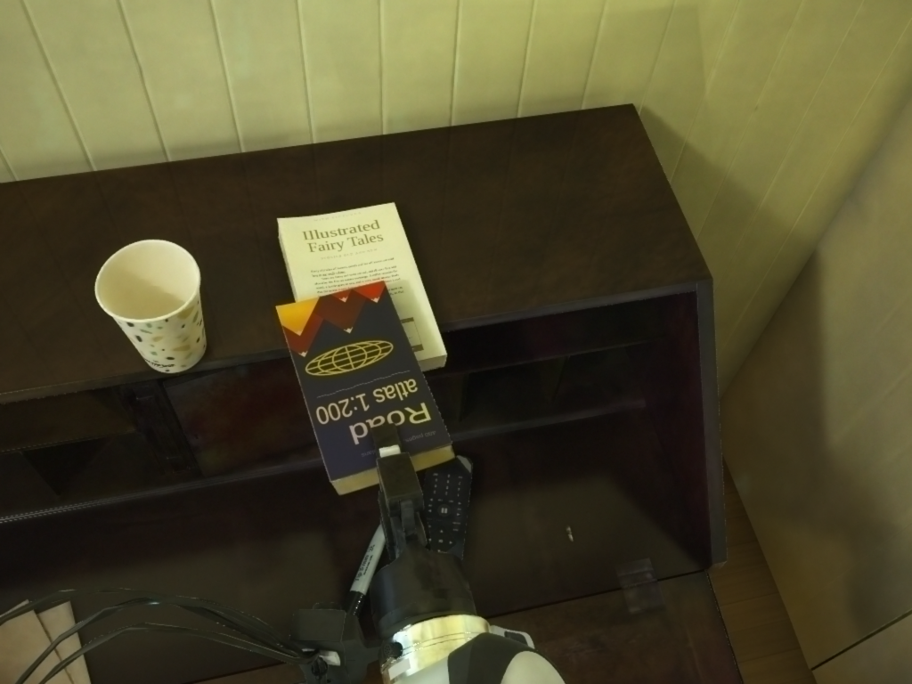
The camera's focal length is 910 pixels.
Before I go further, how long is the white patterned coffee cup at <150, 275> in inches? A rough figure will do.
5 inches
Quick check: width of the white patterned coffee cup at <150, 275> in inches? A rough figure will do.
3 inches
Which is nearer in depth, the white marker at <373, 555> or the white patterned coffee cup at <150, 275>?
the white patterned coffee cup
